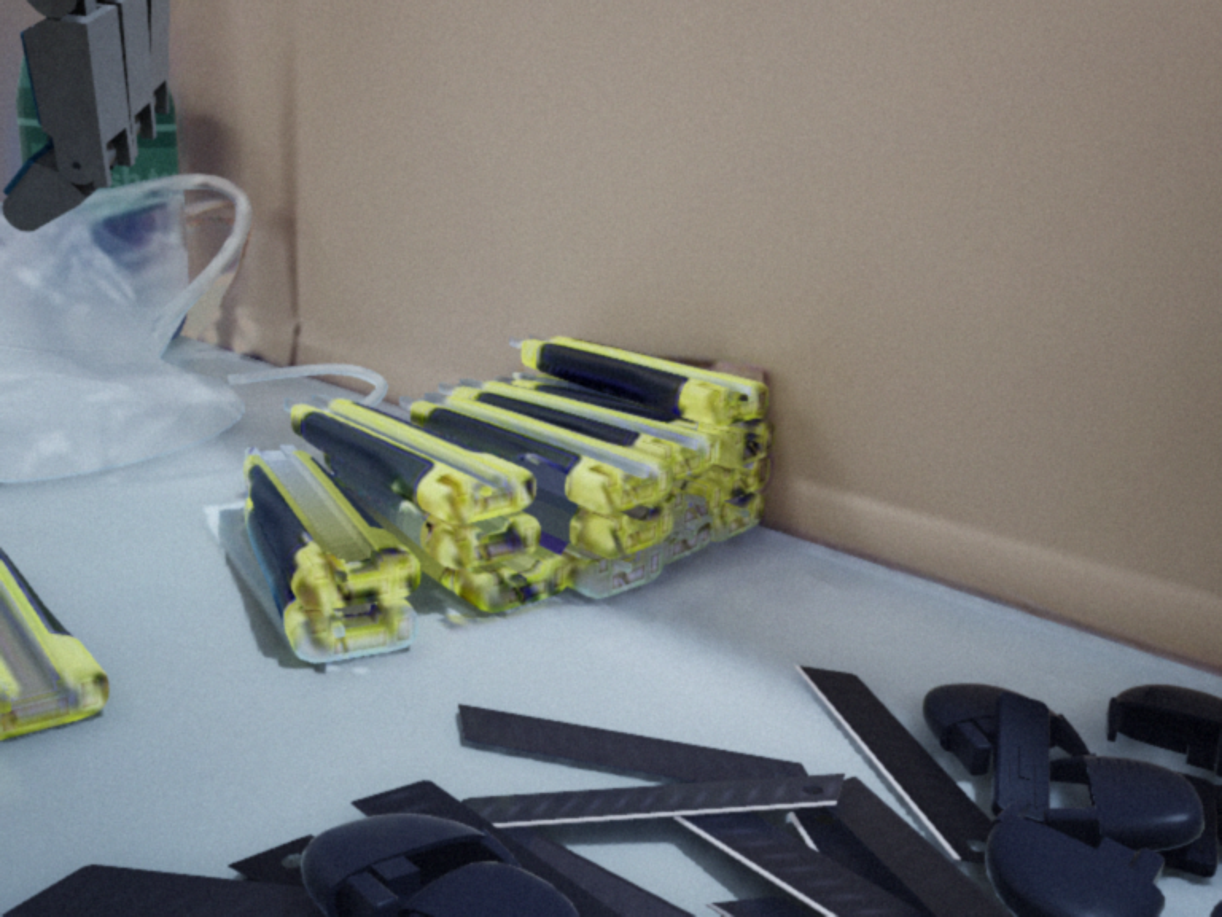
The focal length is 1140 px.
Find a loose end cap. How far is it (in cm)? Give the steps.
Location: (1057, 863)
Opposite edges: (985, 857), (1163, 857)
Size in the image = 1163 - 985 = 178 px
Real size ≈ 4.0 cm
Depth = focal length × real size / size in the image = 1140 × 4.0 / 178 = 25.6 cm
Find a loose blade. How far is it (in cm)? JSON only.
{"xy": [780, 852], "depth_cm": 25.8}
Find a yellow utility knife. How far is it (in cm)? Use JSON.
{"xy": [645, 374], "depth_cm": 47.4}
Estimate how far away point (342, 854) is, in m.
0.23
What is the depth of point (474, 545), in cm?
38.1
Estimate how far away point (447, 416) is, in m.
0.45
